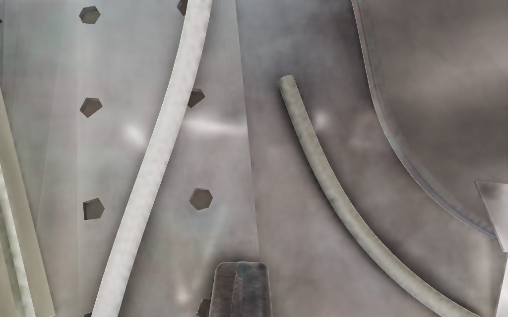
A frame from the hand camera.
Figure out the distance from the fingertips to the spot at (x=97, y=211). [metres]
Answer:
0.04 metres
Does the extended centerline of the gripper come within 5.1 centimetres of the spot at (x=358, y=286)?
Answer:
yes
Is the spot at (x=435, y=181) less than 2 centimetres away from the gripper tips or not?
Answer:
no
